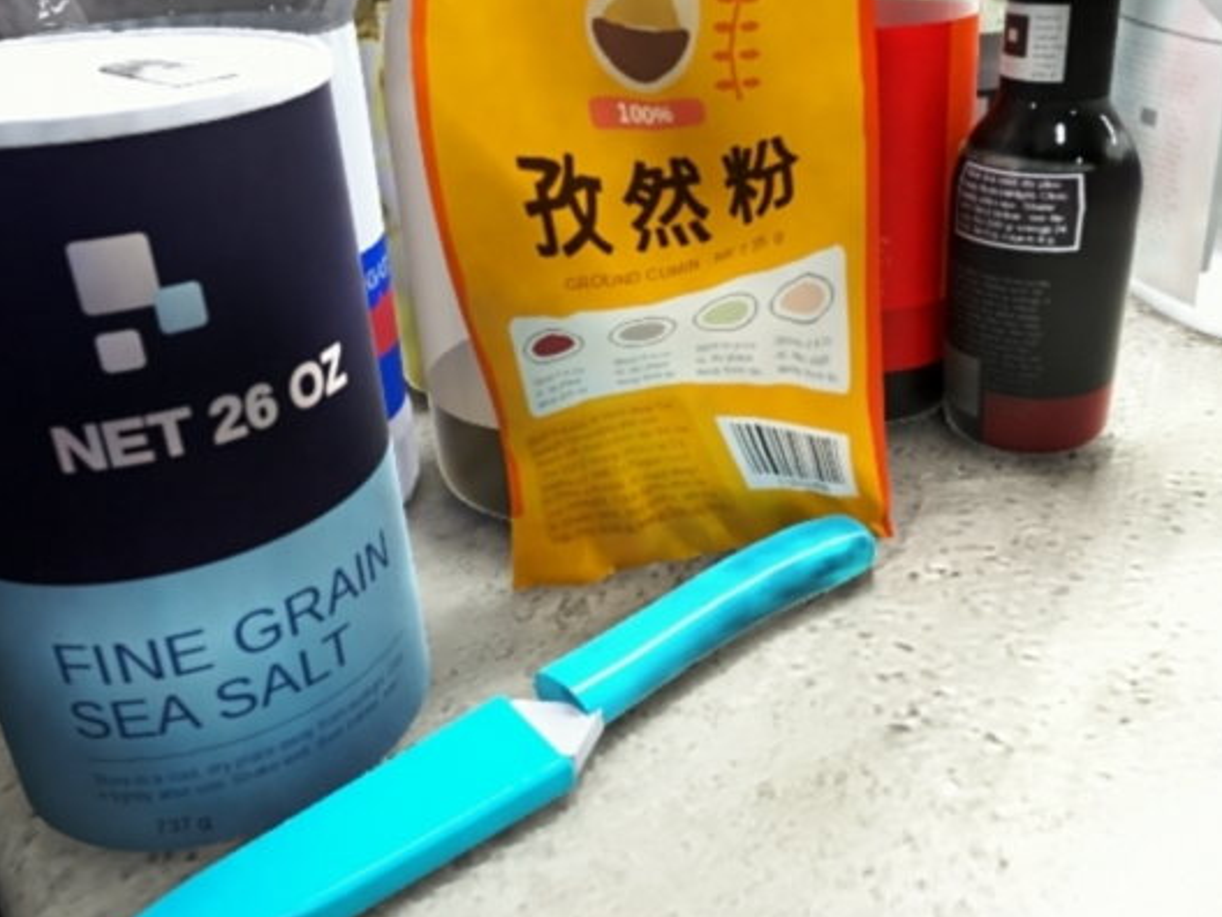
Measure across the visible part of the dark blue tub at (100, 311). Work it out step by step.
Real span ~ 15.3 cm
Edge pixels: (55, 34), (187, 849)
Apparent span = sqrt((187 - 55)**2 + (849 - 34)**2) = 826 px
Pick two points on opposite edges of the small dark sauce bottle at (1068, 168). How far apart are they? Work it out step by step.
Real span ~ 5.0 cm
Edge pixels: (956, 162), (1142, 172)
Apparent span = sqrt((1142 - 956)**2 + (172 - 162)**2) = 186 px
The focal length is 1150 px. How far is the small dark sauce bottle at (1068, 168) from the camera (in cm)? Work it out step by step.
Depth = focal length * real span / apparent span = 1150 * 5.0 / 186 = 30.9 cm
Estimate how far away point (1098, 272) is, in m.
0.313
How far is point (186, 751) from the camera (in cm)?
20.9
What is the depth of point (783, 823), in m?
0.217
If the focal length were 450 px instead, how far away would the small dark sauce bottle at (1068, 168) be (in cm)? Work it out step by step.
Depth = focal length * real span / apparent span = 450 * 5.0 / 186 = 12.1 cm
